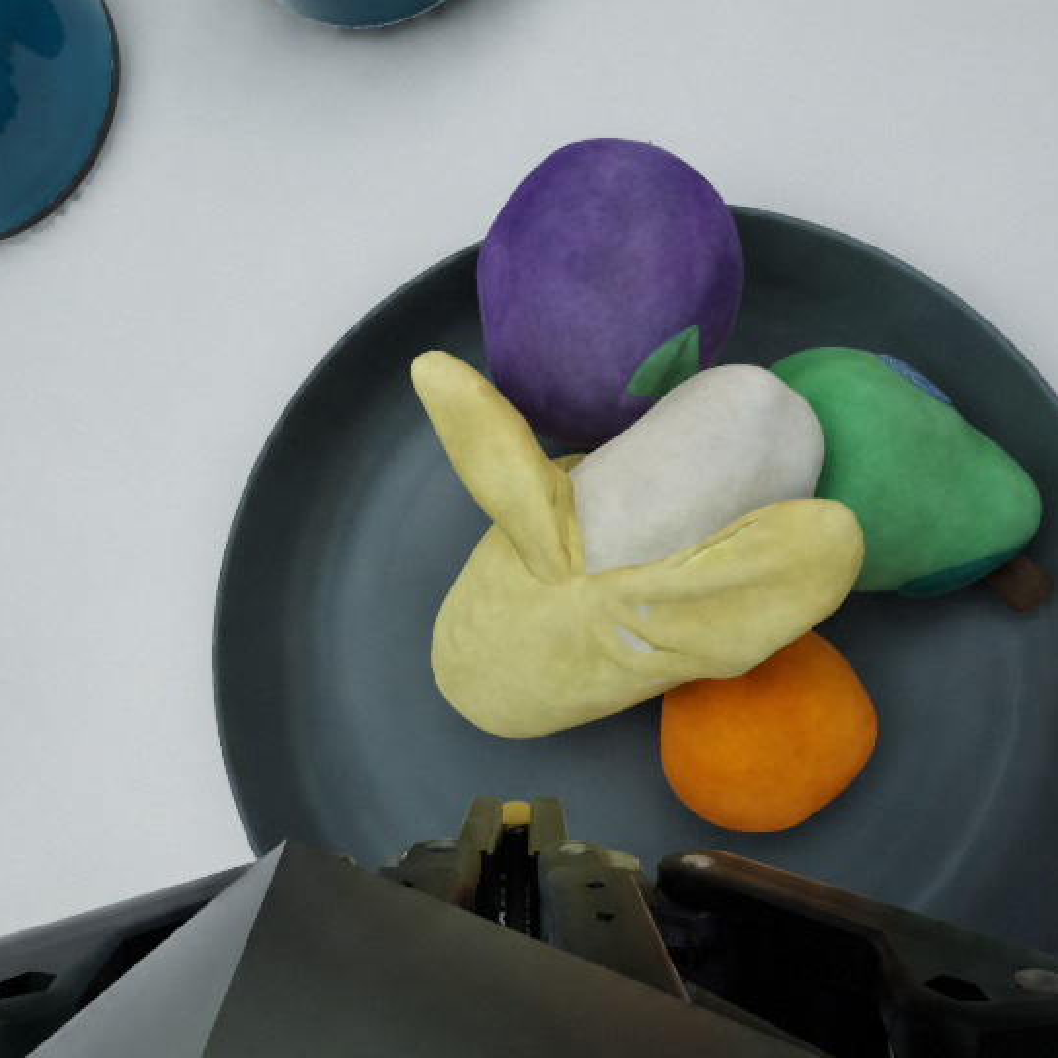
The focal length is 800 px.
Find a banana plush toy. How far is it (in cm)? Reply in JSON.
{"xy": [694, 589], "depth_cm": 15.9}
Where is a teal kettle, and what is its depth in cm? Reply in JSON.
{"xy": [14, 80], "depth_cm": 26.8}
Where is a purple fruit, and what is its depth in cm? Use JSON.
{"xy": [632, 308], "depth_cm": 17.4}
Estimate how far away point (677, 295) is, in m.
0.17
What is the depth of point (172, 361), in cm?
29.0
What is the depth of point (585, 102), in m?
0.27
